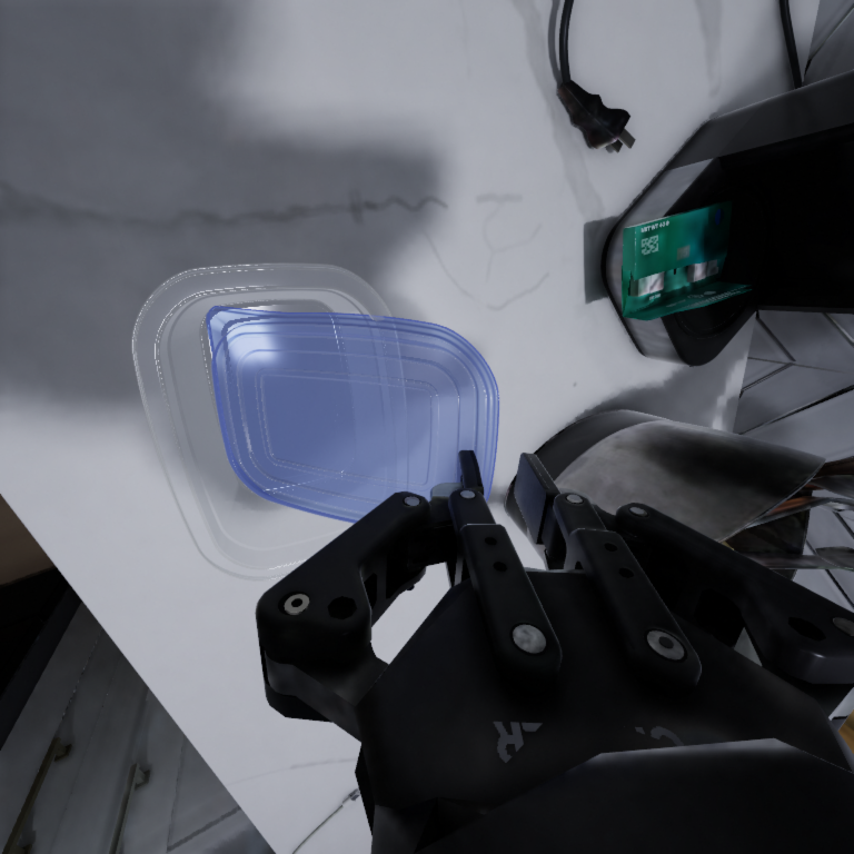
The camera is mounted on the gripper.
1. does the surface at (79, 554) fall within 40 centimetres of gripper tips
yes
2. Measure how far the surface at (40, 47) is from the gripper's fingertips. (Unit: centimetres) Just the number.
26.0
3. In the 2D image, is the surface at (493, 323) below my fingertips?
no
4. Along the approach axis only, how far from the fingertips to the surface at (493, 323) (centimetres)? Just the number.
14.0
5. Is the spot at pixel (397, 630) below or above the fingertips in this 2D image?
below
